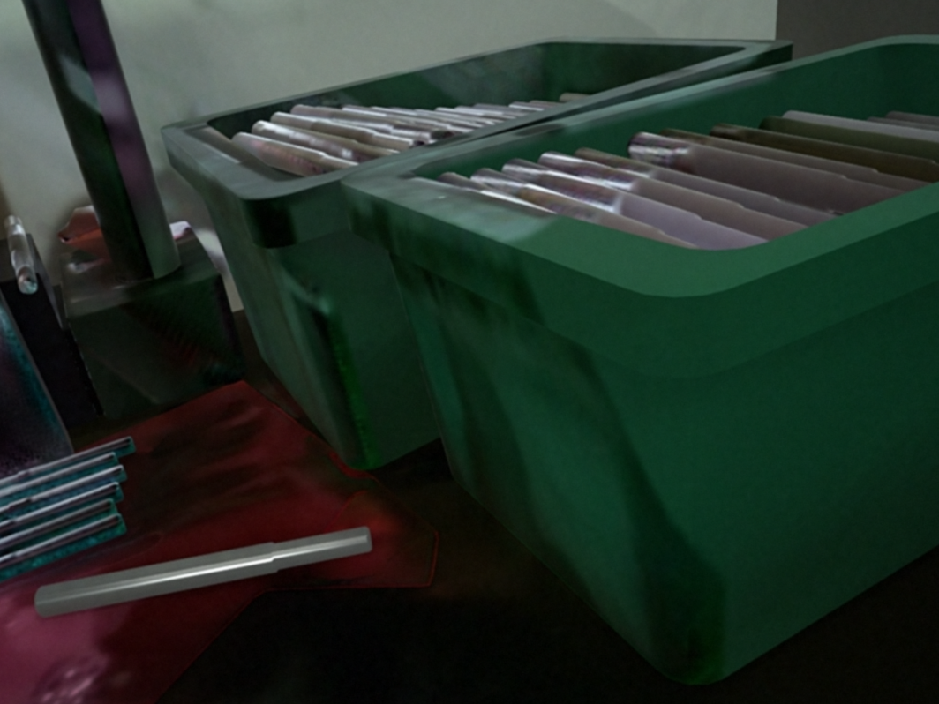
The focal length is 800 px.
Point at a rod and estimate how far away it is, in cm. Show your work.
Position in the image: (153, 584)
Endpoints: (34, 603), (370, 537)
Apparent size = √((370 - 34)² + (603 - 537)²) = 342 px
Real size ≈ 12.4 cm
Depth = focal length · real size / apparent size = 800 · 12.4 / 342 = 29.0 cm
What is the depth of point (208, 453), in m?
0.387
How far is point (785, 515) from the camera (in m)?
0.214
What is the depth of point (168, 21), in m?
0.472
